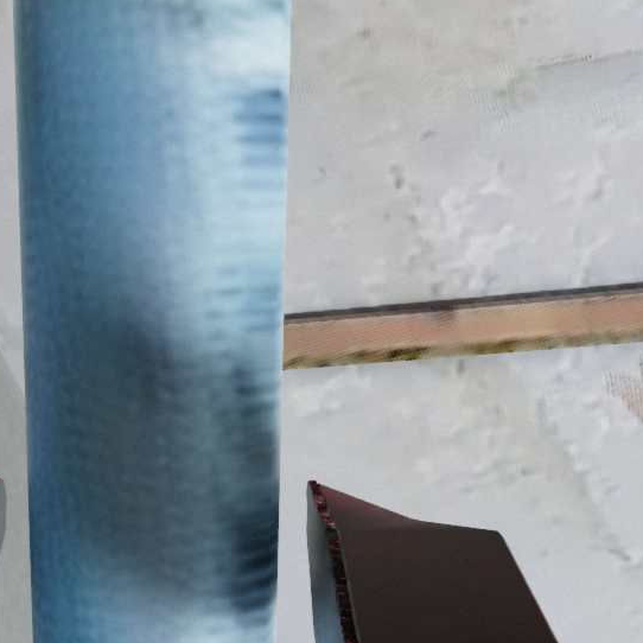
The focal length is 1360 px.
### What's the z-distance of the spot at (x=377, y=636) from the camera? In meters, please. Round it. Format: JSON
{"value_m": 0.08}

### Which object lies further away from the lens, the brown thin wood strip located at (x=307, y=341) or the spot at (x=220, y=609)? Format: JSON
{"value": "brown thin wood strip located at (x=307, y=341)"}

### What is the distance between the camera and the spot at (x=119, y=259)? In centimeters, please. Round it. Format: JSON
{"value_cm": 10}

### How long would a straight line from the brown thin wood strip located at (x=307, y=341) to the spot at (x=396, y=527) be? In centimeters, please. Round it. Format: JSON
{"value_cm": 53}

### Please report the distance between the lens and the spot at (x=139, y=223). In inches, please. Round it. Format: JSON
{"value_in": 4}

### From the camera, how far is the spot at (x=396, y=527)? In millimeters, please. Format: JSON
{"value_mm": 95}

